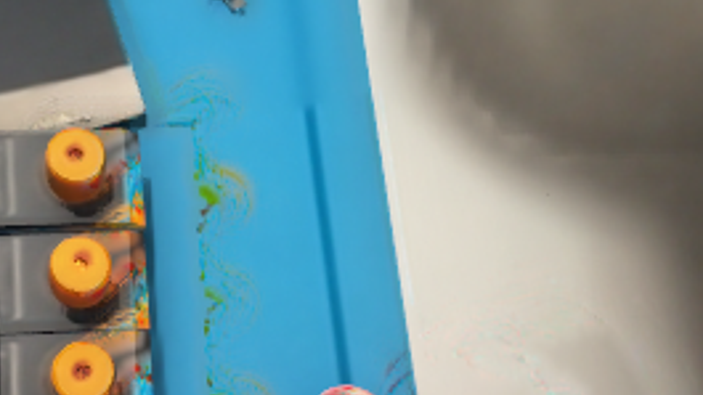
Input: What's the camera's distance to the black block at (72, 277), in cm? A rough figure will do.
Output: approximately 21 centimeters
Input: What depth does the camera see the spot at (128, 231) at, in cm? A rough figure will do.
Output: approximately 23 centimeters
Input: Who's farther from the camera here, the spot at (9, 62) or the spot at (94, 160)?
Output: the spot at (9, 62)
Input: What's the camera depth reading for the spot at (96, 181), in cm? A rough figure will do.
Output: approximately 22 centimeters
